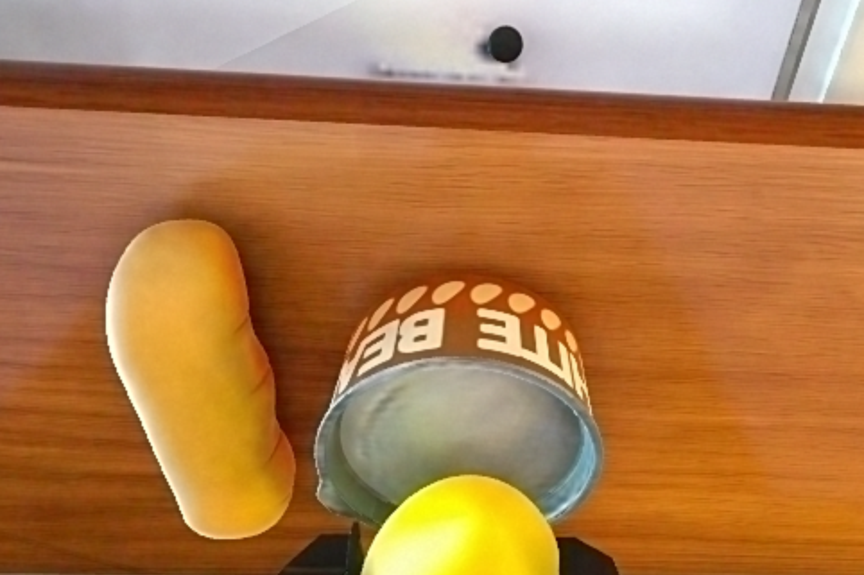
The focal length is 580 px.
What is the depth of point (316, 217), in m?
0.135
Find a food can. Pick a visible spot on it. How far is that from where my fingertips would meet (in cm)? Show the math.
Where the fingertips would meet: pixel (462, 571), depth ≈ 12.2 cm
Food can: pixel (492, 317), depth ≈ 13.0 cm
Ahead = object depth - fingertip depth = 13.0 - 12.2 = 0.8 cm
Right of the fingertips ≈ 0.6 cm
Down from the fingertips ≈ -5.3 cm
Total distance = sqrt(ahead^2 + right^2 + down^2) = sqrt(0.8^2 + 0.6^2 + (-5.3)^2) = 5.4 cm
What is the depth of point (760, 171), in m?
0.131
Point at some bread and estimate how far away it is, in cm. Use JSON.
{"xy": [176, 348], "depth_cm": 11.6}
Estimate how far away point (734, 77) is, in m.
0.159
